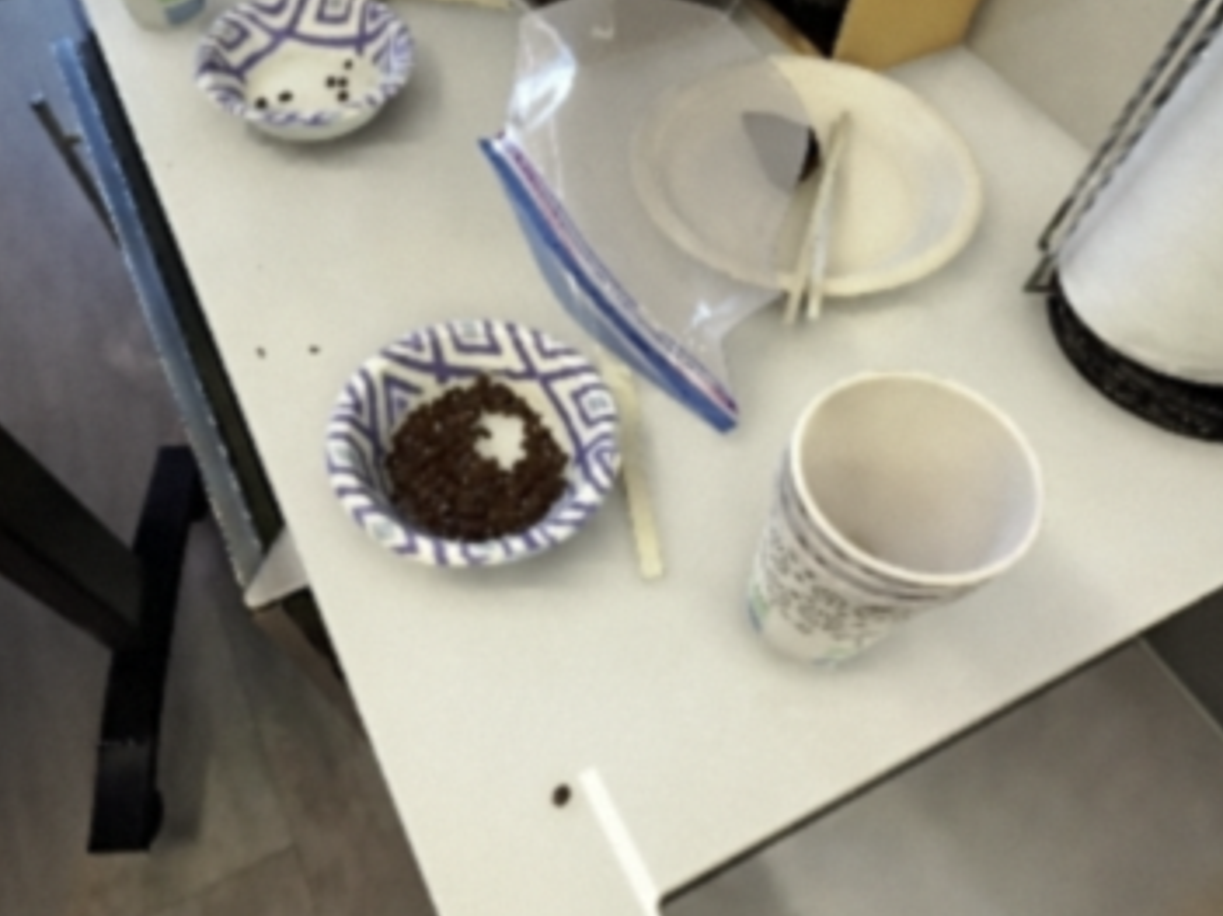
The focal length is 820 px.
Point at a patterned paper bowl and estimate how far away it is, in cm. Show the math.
Position in the image: (353, 437)
Opposite edges: (327, 442), (619, 442)
Size in pixels = 619 - 327 = 292 px
Actual size ≈ 14.9 cm
Depth = focal length * actual size / size in pixels = 820 * 14.9 / 292 = 41.8 cm
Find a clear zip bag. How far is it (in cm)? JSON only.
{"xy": [618, 228], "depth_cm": 46.9}
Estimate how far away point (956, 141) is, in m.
0.543
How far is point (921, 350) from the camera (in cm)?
49.2
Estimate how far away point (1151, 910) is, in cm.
50.2
